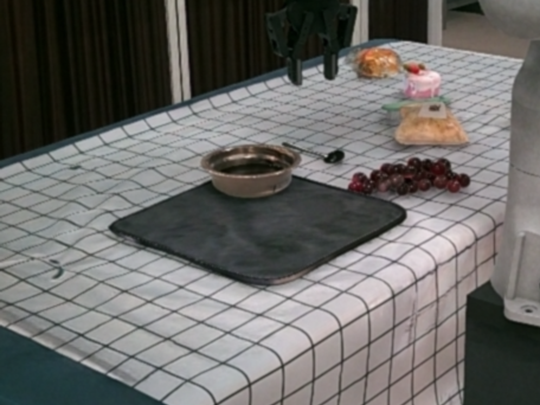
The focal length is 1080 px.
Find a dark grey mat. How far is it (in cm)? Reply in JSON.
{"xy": [270, 240], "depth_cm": 128.9}
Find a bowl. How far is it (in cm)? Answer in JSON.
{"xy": [235, 172], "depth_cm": 147.6}
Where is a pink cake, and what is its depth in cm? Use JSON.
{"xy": [428, 87], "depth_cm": 188.3}
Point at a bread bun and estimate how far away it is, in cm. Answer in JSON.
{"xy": [373, 69], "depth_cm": 198.6}
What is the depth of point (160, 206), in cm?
139.5
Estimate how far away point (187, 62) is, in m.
2.229
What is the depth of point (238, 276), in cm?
119.7
